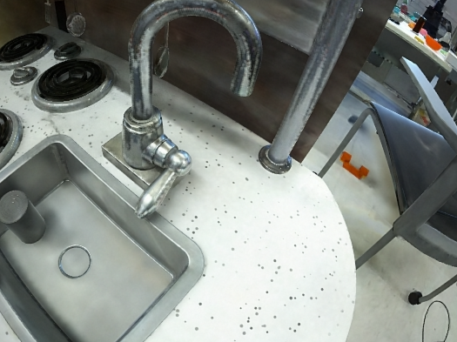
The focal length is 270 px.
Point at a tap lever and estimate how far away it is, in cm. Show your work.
Pixel: (155, 198)
Edges: (136, 203), (182, 149)
Span in the image = sqrt((182 - 136)^2 + (203 - 149)^2) = 71 px
Actual span: about 6.5 cm
Distance from the camera = focal length * actual span / span in the image = 270 * 6.5 / 71 = 24.7 cm
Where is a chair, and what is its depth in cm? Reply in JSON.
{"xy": [436, 171], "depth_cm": 57.2}
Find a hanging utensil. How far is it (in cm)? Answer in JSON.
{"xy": [77, 25], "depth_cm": 35.1}
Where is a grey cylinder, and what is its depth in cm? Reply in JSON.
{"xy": [9, 204], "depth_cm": 26.2}
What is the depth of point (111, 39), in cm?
41.5
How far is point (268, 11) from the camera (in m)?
0.206
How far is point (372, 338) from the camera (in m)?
0.675
